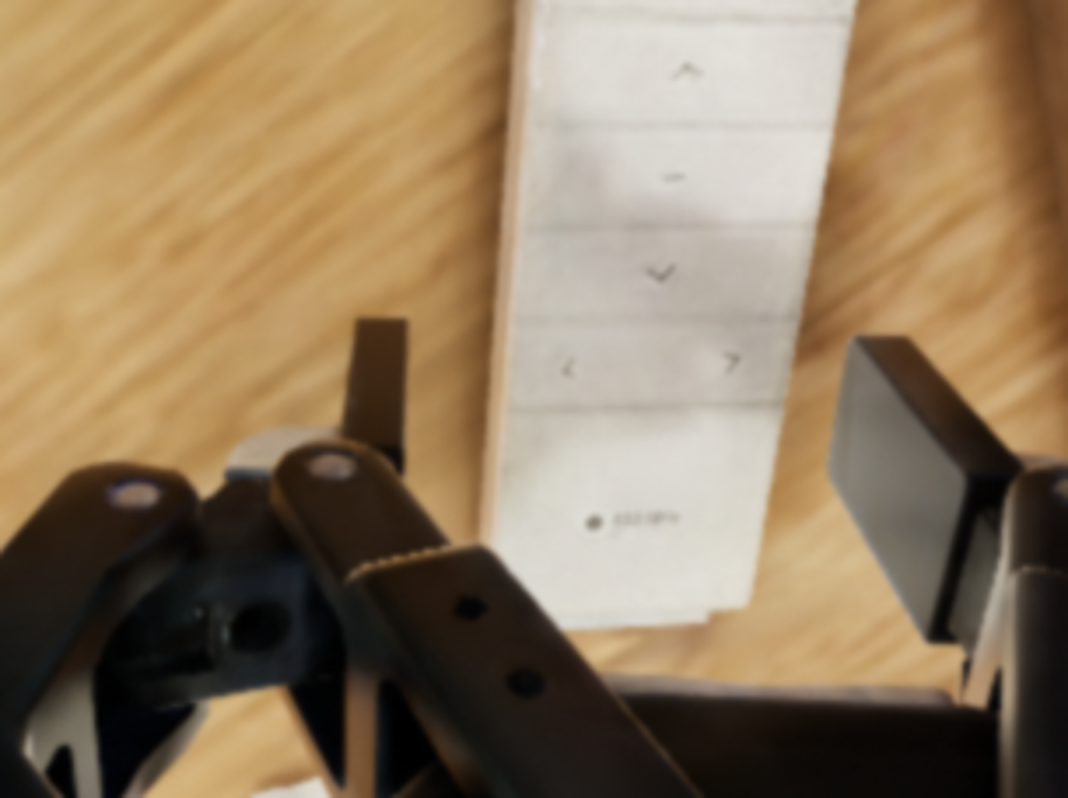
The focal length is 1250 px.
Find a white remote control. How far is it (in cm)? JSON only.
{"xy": [698, 274], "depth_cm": 17.4}
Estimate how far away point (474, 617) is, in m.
0.10
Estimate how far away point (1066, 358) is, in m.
0.20
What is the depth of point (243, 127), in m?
0.17
